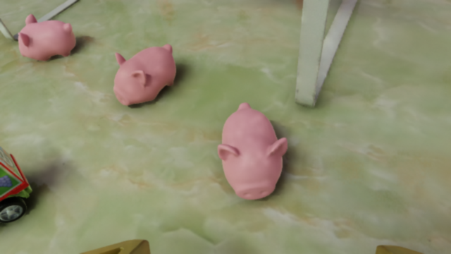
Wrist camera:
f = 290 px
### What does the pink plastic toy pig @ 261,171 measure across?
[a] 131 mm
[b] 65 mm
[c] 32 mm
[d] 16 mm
c

